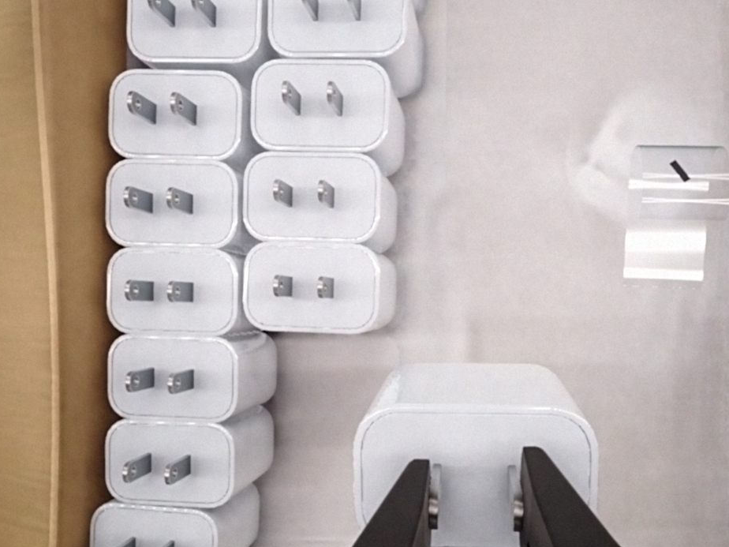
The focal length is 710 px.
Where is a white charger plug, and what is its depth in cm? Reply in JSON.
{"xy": [307, 207], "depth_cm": 21.2}
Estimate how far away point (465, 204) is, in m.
0.250
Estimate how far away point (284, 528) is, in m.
0.262
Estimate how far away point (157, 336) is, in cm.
21.9
